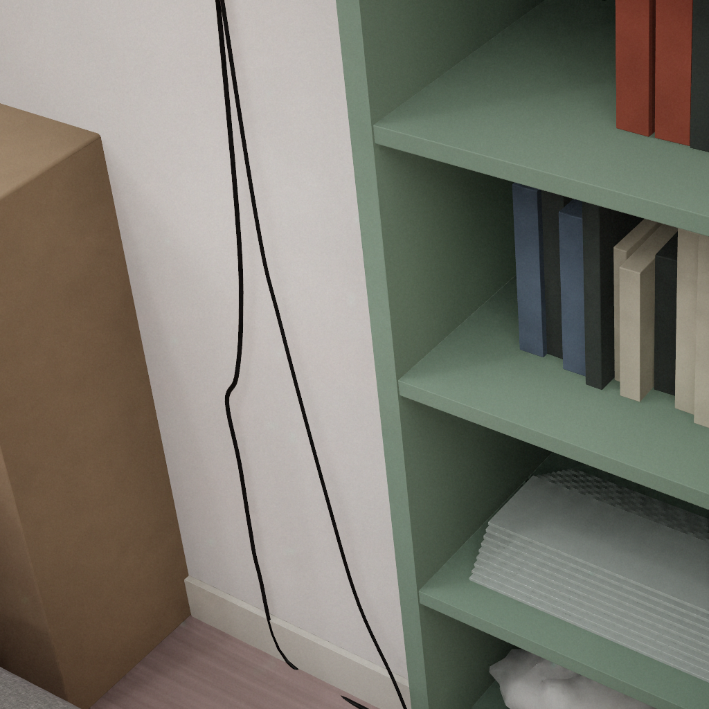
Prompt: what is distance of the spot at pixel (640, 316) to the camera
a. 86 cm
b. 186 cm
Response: b

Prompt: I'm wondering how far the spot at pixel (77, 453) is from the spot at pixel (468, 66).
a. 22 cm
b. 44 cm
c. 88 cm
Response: c

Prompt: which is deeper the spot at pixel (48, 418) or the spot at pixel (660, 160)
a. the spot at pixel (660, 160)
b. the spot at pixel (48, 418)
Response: b

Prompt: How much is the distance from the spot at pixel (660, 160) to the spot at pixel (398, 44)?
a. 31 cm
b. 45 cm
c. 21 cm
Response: a

